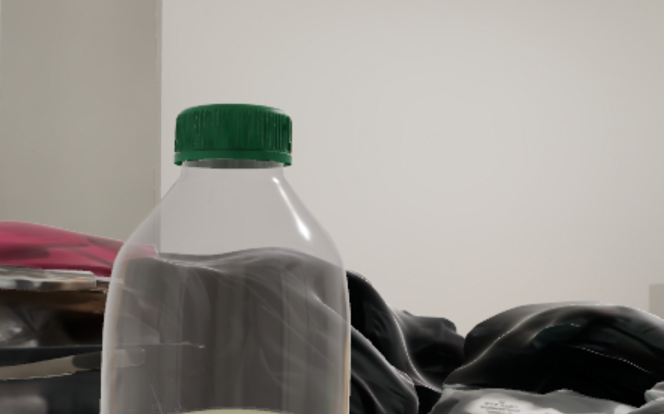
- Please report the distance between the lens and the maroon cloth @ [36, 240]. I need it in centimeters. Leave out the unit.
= 43.8
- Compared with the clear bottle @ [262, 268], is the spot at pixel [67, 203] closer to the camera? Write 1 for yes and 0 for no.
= 0
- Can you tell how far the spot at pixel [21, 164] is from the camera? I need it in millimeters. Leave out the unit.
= 1540
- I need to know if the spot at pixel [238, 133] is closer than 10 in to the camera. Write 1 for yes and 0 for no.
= 1
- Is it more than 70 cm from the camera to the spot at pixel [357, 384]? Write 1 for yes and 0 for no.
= 0
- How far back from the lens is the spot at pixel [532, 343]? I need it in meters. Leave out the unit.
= 0.535
